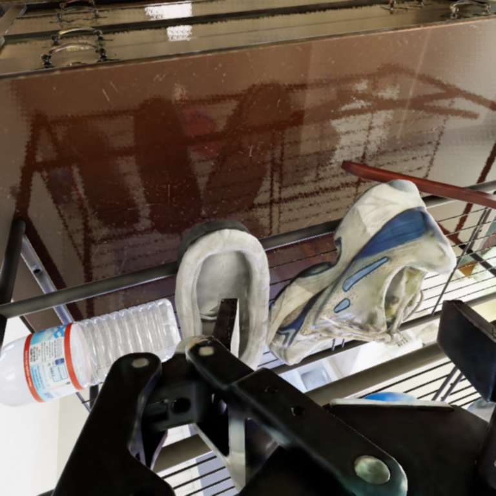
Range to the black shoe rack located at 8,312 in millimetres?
The black shoe rack located at 8,312 lies at roughly 323 millimeters from the camera.

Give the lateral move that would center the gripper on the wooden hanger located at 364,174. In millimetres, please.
Measured sideways from the fingers, the position of the wooden hanger is 92 millimeters to the right.

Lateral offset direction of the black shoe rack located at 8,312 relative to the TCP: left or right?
To line up with the black shoe rack located at 8,312, the gripper must shift left.

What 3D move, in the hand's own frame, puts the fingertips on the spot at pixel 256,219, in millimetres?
The TCP reaches the spot at pixel 256,219 after a tool-frame translation of 39 millimeters to the left, 44 millimeters down and 389 millimeters forward.

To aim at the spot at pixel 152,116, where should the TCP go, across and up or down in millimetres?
In the wrist camera view, aligning the jaws with the spot at pixel 152,116 takes a move of 154 millimeters to the left and 98 millimeters up.

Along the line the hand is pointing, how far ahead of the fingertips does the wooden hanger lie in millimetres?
The forward distance from the fingertips along the approach axis to the wooden hanger is 290 millimeters.

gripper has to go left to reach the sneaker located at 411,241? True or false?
false

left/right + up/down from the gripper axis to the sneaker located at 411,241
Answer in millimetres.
The alignment correction needed for the sneaker located at 411,241 in the tool frame is 107 millimeters to the right and 17 millimeters down.

